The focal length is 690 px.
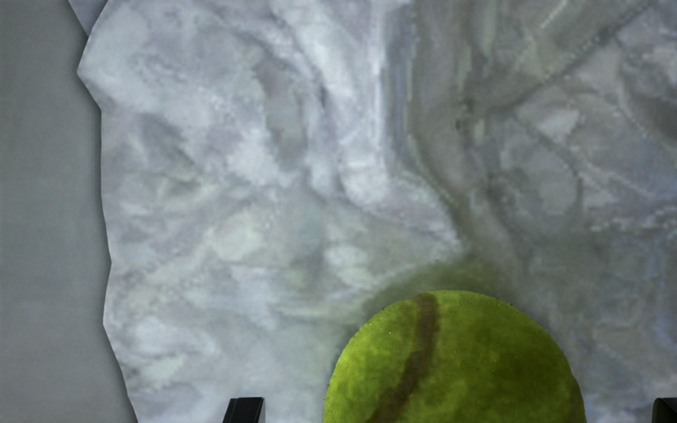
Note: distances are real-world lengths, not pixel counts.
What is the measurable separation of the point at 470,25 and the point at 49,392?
0.519 feet

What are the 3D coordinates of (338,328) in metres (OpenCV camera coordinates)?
(0.000, 0.032, 0.193)

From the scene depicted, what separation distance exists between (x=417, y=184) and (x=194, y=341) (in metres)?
0.076

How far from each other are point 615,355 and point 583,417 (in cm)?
4.7

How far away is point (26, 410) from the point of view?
0.672ft

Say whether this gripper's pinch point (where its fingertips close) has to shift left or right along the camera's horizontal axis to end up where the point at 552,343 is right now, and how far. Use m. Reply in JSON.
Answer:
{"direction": "right", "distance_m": 0.024}

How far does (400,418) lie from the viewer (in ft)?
0.475

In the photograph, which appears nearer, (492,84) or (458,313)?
(458,313)

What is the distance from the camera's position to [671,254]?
0.595 ft

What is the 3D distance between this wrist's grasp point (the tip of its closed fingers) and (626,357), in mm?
65

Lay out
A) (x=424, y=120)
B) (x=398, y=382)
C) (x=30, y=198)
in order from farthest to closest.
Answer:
(x=30, y=198) > (x=424, y=120) > (x=398, y=382)

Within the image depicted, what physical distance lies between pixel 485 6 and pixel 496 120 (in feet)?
0.097

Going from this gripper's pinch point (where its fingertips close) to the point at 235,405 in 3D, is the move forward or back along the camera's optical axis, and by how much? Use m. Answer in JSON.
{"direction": "back", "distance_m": 0.021}

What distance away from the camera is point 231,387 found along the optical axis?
0.641 feet

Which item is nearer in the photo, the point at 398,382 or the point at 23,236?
the point at 398,382

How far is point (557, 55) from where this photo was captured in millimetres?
182

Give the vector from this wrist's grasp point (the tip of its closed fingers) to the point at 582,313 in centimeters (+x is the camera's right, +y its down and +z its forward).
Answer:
(4.1, -2.0, 2.5)

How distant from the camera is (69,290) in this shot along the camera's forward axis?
0.199m

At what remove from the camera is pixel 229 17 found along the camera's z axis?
0.568 feet

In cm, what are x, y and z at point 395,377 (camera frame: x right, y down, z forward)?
(1.2, 3.6, 14.9)

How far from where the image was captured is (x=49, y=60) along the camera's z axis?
187mm

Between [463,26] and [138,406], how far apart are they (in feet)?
0.451

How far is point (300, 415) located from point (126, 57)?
0.109 meters

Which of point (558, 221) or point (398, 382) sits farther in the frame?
point (558, 221)

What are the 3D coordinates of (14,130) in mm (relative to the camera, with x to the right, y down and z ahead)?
(-89, -22, 191)

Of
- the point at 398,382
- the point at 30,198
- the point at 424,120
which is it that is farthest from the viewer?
the point at 30,198

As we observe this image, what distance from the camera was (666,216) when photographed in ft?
0.589
